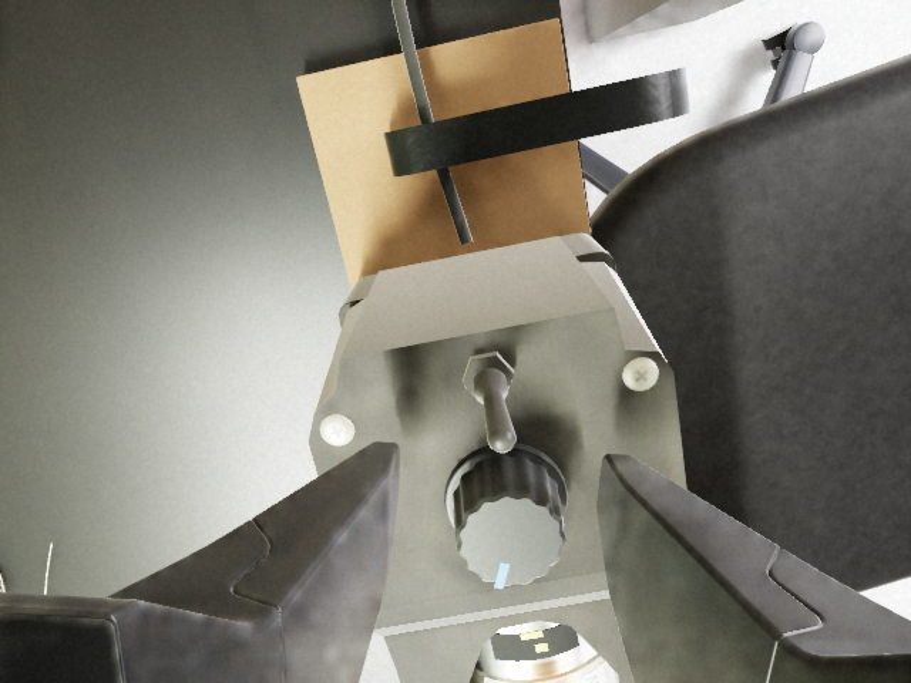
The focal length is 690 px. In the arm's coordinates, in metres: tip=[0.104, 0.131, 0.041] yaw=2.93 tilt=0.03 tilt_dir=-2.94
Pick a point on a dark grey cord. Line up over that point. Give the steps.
Dark grey cord: pixel (400, 7)
Where the gripper would land: (496, 459)
Offset right in the image ≈ -0.026 m
Offset up in the image ≈ 0.081 m
Image right, in the arm's axes = (cos(yaw), sin(yaw)) = (cos(2.93), sin(2.93)) = (-0.978, 0.210)
Image up, in the arm's axes = (-sin(yaw), cos(yaw)) = (-0.210, -0.978)
Move = offset right × image right + offset up × image up = -0.026 × (-0.978, 0.210) + 0.081 × (-0.210, -0.978) = (0.008, -0.085) m
Goal = tip + move = (0.104, 0.131) + (0.008, -0.085) = (0.112, 0.046) m
Length of the move = √(0.008² + (-0.085)²) = 0.085 m
Lined up before the move (within 0.02 m)? 0.085 ≥ 0.02, so no
